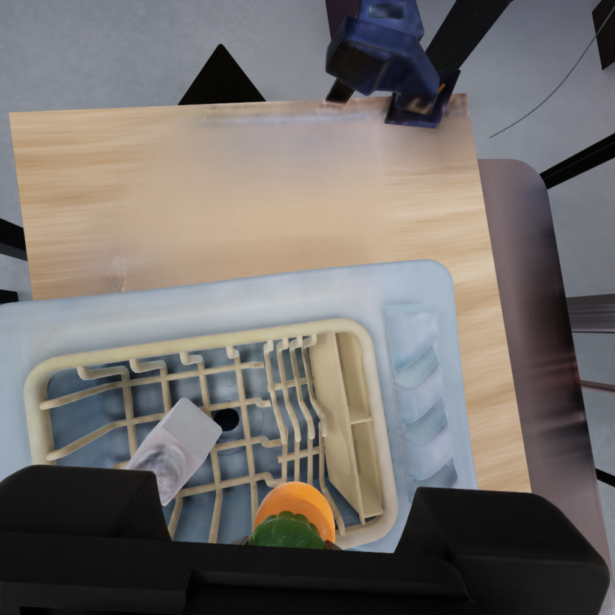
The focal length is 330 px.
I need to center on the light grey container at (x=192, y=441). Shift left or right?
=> Left
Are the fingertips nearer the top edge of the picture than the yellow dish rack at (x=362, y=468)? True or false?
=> False
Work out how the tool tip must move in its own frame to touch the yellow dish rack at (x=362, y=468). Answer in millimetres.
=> Right: 47 mm / down: 33 mm / forward: 86 mm
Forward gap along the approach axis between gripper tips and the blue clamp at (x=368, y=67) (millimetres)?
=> 166 mm
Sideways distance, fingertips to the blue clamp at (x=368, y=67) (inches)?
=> Right: 2.1 in
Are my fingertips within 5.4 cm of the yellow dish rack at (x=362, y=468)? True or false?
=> False
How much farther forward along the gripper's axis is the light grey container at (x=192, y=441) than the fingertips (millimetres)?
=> 52 mm
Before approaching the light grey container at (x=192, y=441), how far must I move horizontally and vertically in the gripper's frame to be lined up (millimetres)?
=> Left: 54 mm / up: 12 mm
